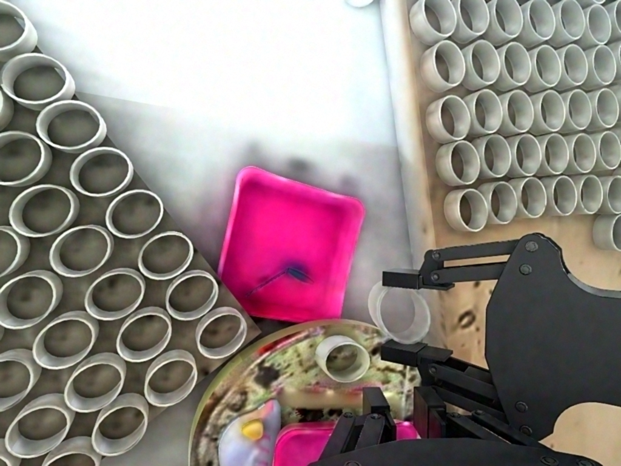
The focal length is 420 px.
Operator: Could you figure out which of the ring at (422, 316) and pixel (116, 241) is farther away? Format: JSON
Robot: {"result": "pixel (116, 241)"}
Operator: Range to pixel (576, 352) in mm? Format: JSON
Robot: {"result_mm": 171}
Operator: What's the distance from my viewpoint to the rings at (66, 402) in mm? Format: JSON
Robot: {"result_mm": 247}
Operator: The ring at (422, 316) and the rings at (66, 402): distance in mm? Format: JSON
Robot: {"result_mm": 213}
